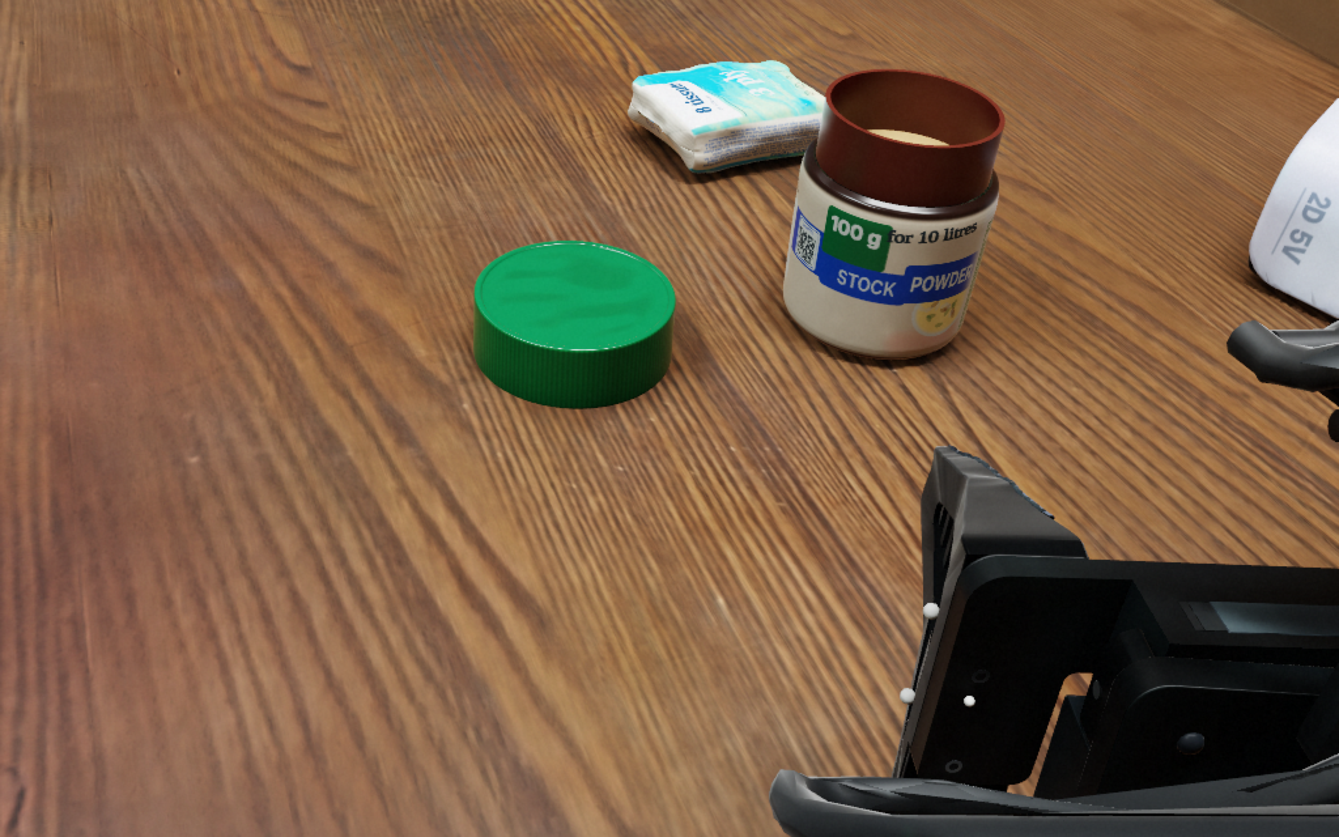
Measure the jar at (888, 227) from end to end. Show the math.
Physical size ≈ 10.1 cm
Edges: (856, 355), (927, 73)
Size in pixels = √((927 − 856)² + (355 − 73)²) = 291 px
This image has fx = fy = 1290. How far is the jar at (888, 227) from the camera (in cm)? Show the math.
Distance from the camera = focal length × physical size / size in pixels = 1290 × 10.1 / 291 = 44.8 cm
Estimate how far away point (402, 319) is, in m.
0.447
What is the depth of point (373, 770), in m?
0.302
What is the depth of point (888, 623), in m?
0.353
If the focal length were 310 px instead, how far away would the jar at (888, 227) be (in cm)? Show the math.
Distance from the camera = focal length × physical size / size in pixels = 310 × 10.1 / 291 = 10.8 cm
